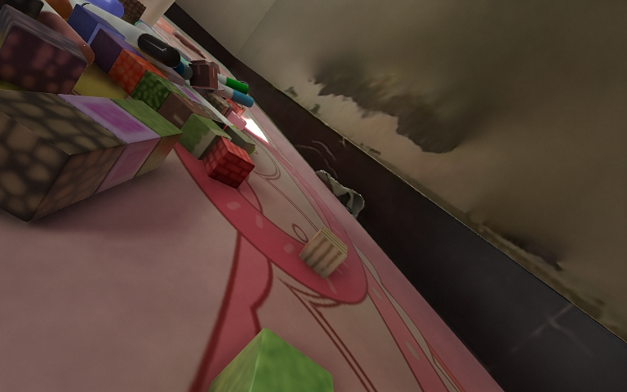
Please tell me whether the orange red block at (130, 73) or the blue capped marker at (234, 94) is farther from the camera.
The blue capped marker, it's more distant.

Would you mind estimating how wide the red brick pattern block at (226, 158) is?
I'd put it at 2.6 cm.

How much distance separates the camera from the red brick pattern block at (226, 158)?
Depth: 14.0 cm.

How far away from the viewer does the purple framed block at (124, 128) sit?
Somewhere near 7.5 cm.

